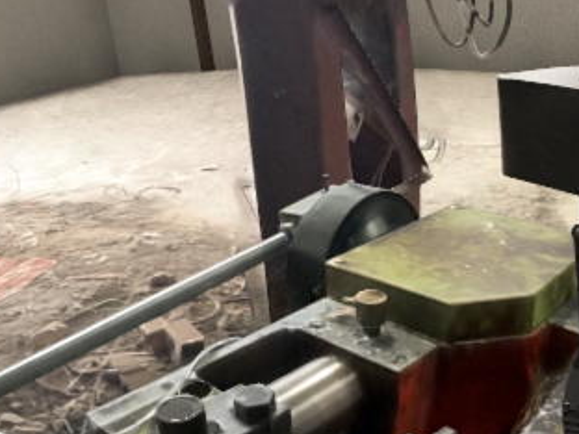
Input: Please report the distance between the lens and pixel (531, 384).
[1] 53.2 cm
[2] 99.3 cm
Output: 1
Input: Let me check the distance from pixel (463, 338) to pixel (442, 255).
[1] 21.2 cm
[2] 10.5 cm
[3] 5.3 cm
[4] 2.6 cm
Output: 2
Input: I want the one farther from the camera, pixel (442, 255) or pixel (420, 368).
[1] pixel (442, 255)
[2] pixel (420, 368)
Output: 1
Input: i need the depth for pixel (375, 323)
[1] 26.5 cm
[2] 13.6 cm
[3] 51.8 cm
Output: 3
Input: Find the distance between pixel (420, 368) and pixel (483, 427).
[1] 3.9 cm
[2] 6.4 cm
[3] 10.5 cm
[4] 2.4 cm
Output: 3
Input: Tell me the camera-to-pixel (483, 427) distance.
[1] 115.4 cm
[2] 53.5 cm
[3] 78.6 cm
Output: 2
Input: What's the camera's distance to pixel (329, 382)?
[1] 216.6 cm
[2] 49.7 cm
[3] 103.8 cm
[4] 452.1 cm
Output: 2
